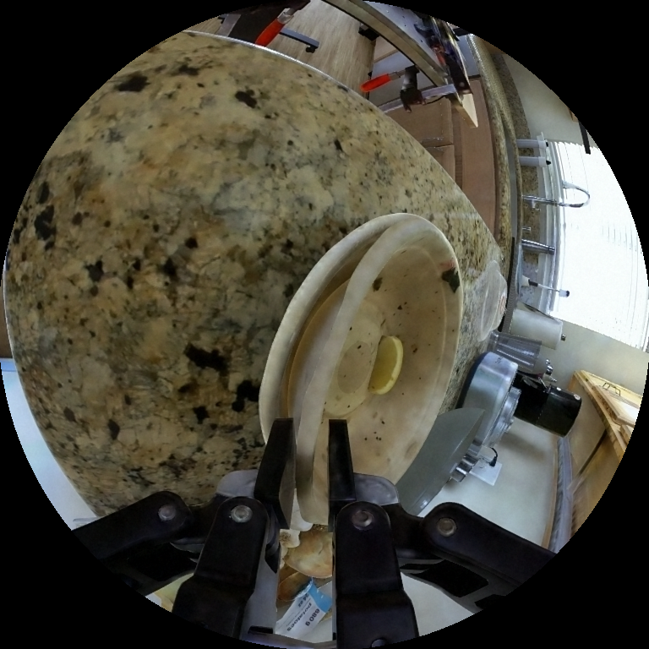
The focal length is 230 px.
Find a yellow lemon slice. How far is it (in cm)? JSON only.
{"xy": [393, 362], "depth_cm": 18.8}
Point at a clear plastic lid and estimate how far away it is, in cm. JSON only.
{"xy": [490, 313], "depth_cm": 42.6}
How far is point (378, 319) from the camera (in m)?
0.19
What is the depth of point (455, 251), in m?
0.28
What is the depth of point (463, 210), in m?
0.28
